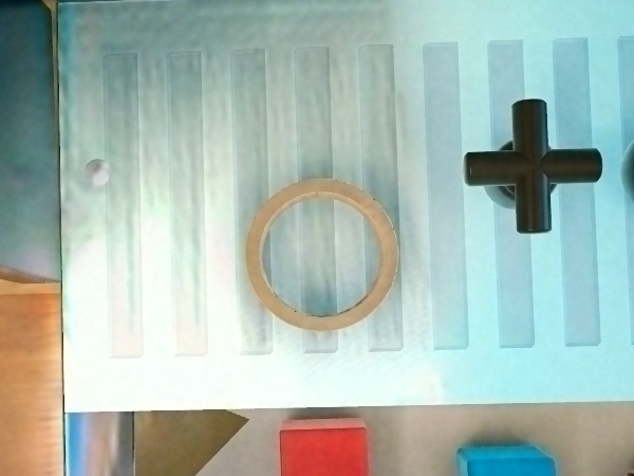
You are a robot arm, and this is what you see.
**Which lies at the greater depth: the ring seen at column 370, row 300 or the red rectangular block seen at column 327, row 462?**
red rectangular block

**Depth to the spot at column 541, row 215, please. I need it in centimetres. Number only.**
24.3

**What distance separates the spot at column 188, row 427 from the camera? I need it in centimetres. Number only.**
35.6

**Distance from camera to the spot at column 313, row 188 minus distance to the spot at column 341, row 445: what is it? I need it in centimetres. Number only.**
-7.3

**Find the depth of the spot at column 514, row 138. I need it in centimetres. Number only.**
24.8

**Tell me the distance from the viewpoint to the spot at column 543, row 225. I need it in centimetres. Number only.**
24.3

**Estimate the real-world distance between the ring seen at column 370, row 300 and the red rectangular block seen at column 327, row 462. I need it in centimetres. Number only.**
9.6

